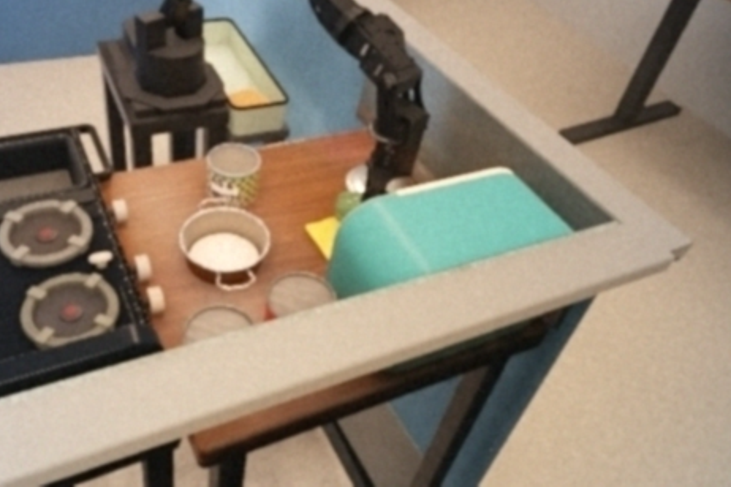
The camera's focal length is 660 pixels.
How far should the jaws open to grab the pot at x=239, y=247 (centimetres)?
10.1
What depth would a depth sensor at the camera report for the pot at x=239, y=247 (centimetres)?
76.2
